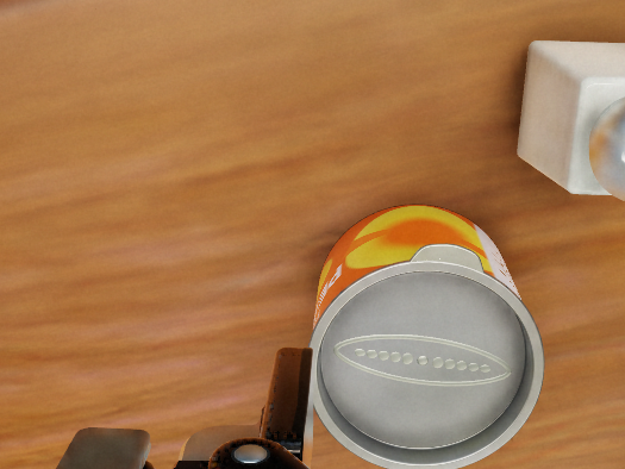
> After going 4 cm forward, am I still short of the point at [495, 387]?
yes
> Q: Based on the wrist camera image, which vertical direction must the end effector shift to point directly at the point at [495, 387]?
down
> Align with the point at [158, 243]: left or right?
left
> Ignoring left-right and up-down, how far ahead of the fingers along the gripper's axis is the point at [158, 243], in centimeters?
~11.4 cm
